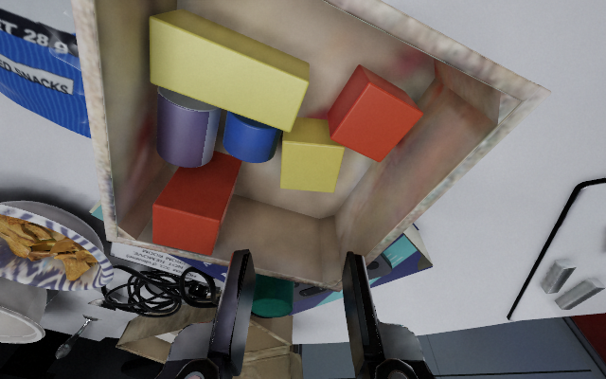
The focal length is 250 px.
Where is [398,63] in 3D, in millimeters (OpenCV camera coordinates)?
(45, -60, 119)

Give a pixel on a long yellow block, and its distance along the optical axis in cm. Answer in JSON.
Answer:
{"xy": [232, 75], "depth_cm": 9.6}

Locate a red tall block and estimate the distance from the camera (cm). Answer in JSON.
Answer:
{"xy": [175, 209], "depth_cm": 11.0}

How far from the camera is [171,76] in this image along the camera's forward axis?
0.10 meters

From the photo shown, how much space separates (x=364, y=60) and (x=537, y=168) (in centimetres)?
20.3

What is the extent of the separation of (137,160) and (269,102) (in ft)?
0.23

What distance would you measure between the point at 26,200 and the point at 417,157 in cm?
36.3

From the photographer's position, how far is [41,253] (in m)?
0.28

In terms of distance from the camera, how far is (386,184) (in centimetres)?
13.4

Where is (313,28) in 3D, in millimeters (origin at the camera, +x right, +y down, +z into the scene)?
(5, -71, 111)

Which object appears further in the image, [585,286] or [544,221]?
[585,286]

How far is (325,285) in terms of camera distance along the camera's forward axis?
0.15 m

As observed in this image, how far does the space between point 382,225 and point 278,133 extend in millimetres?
69

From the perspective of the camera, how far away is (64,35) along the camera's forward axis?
12.9 cm

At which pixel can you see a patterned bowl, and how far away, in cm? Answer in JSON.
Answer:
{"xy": [100, 274], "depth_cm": 28.4}

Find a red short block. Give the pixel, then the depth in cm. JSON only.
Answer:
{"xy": [355, 117], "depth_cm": 10.7}

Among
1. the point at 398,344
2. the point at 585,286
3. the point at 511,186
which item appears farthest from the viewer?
the point at 585,286

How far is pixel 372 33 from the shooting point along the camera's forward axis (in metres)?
0.11

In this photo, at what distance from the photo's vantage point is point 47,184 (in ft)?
0.79

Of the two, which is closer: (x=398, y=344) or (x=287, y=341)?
(x=398, y=344)

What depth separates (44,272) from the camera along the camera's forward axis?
0.972ft
